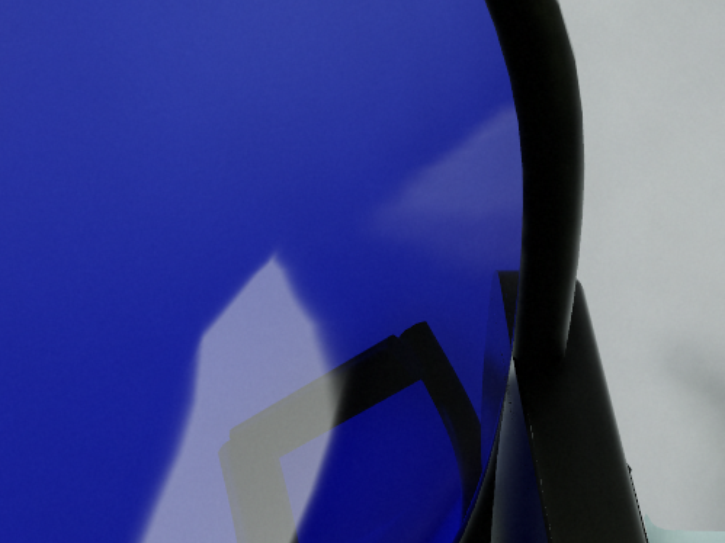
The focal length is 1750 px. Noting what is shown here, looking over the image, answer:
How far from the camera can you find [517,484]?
12.5cm

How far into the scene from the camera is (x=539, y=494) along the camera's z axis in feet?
0.378

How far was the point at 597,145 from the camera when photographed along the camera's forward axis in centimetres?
19.4

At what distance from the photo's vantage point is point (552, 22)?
4.14 inches

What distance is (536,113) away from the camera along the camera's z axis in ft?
0.357

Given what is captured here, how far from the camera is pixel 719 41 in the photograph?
0.179 metres

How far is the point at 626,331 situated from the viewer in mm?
201

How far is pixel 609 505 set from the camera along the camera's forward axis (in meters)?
0.115

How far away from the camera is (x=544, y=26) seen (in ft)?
0.344
